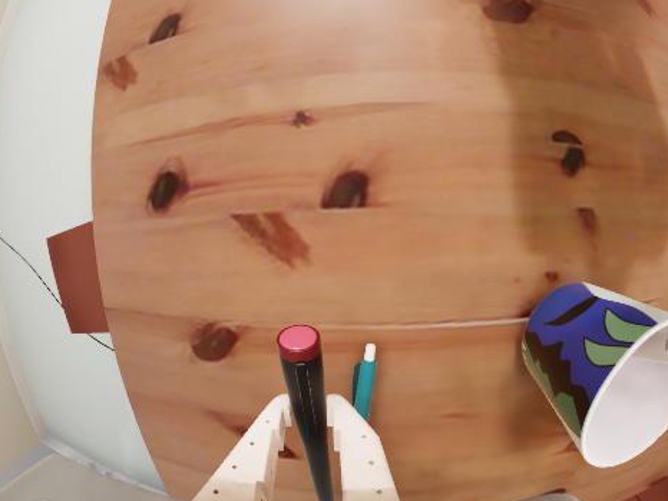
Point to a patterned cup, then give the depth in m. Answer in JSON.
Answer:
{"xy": [614, 410], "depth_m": 0.127}

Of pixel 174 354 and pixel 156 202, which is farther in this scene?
pixel 174 354

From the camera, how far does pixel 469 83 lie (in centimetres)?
16.9

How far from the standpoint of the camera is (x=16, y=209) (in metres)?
1.12

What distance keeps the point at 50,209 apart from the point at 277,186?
1.54 meters

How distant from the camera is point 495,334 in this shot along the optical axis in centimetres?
19.3

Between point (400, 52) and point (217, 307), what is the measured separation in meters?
0.21

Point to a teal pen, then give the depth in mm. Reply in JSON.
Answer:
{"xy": [359, 390], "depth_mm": 201}

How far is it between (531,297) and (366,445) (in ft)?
0.52

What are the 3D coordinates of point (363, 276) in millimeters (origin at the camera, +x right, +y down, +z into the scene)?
(18, 16, 197)

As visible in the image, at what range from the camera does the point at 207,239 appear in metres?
0.21

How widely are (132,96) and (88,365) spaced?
159.5 centimetres

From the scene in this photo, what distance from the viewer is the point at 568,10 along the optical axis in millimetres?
145

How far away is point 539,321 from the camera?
163mm

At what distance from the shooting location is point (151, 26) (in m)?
0.18

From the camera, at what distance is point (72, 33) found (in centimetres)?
92.8

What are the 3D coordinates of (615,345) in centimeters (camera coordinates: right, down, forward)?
(11.7, 4.1, 9.6)

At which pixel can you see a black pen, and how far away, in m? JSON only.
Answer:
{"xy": [307, 388], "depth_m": 0.093}

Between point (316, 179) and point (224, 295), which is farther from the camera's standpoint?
point (224, 295)
